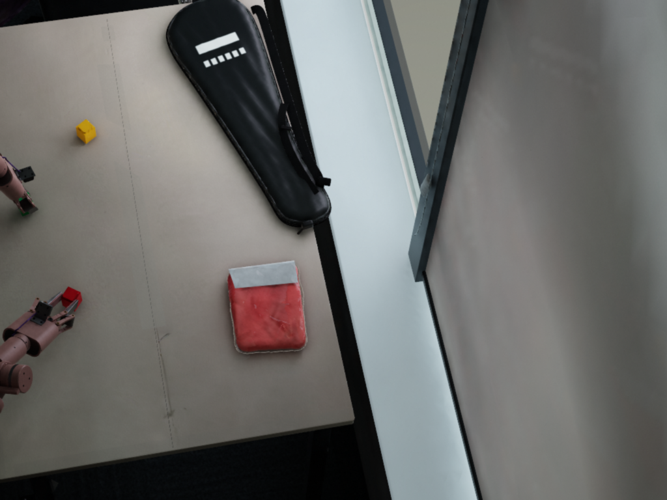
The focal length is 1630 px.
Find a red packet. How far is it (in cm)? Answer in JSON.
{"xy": [270, 287], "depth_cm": 360.5}
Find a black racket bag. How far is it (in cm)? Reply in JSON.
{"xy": [262, 131], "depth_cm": 379.3}
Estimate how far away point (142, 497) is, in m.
4.22
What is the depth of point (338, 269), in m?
4.18
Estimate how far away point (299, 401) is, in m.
3.52
